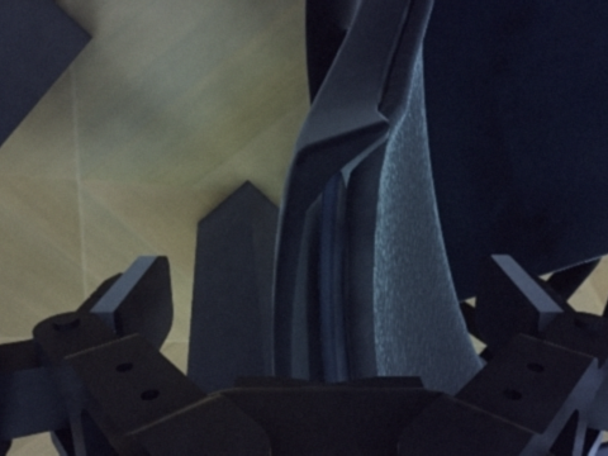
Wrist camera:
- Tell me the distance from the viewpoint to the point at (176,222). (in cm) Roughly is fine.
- approximately 109 cm
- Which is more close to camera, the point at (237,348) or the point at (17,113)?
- the point at (17,113)
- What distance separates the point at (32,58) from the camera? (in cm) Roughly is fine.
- approximately 67 cm
